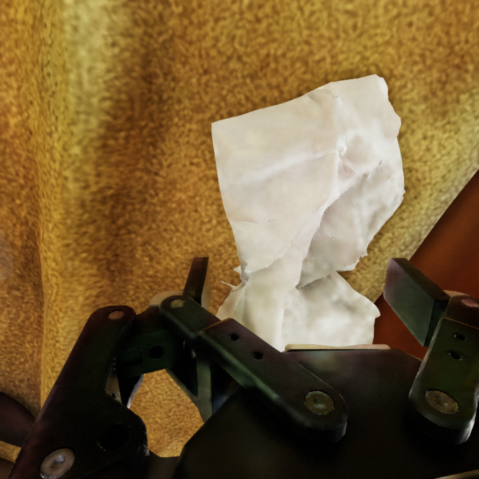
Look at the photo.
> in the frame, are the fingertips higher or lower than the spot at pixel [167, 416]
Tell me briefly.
In the frame, the fingertips appear higher than the spot at pixel [167, 416].
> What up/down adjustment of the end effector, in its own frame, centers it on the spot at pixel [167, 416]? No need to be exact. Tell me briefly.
Move 5in down.
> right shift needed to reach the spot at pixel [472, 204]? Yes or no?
yes
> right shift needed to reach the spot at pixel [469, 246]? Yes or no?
yes
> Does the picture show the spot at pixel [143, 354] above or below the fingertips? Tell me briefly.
In the picture, the spot at pixel [143, 354] is below the fingertips.
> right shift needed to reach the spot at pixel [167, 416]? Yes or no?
no
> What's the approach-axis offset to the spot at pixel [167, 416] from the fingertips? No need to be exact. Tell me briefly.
Approx. 1in.
